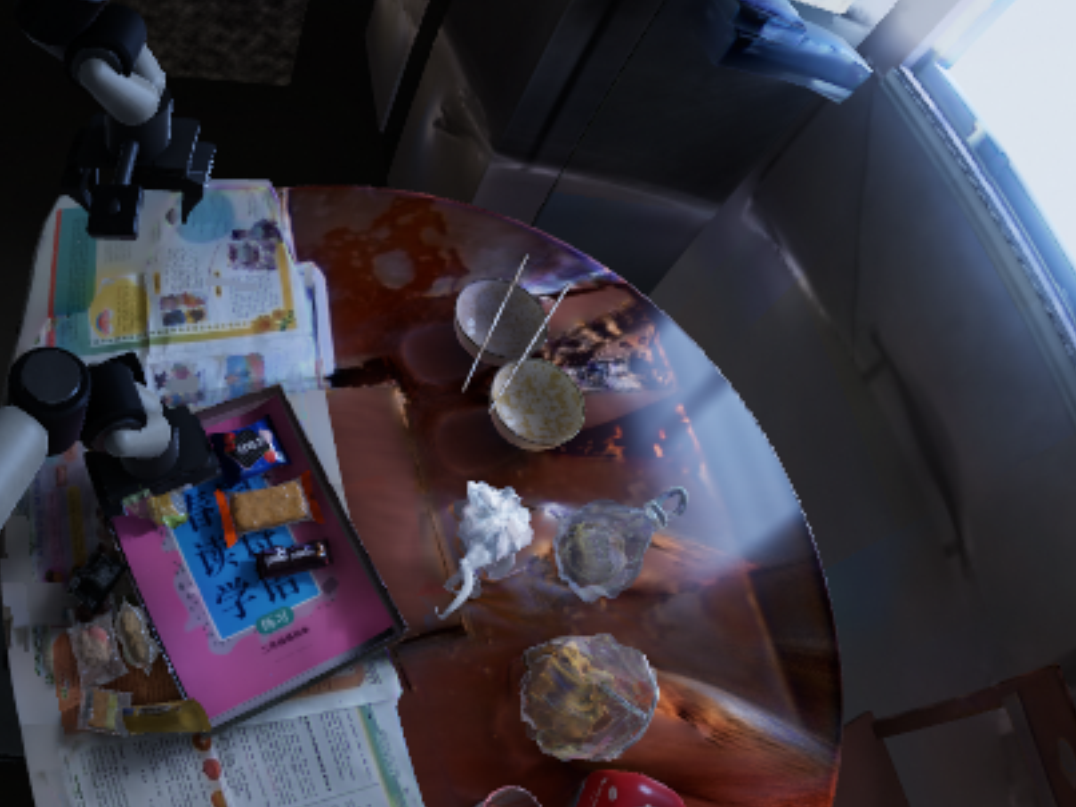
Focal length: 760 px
Estimate the clear bag at (570,706)'s real width, not how big it looks in the image.
Approx. 142 mm.
What distance separates the clear plastic bag at (612,551) from the camera?
Approx. 807 mm.
How much distance separates the camera from the clear bag at (570,706)?
Approx. 732 mm.
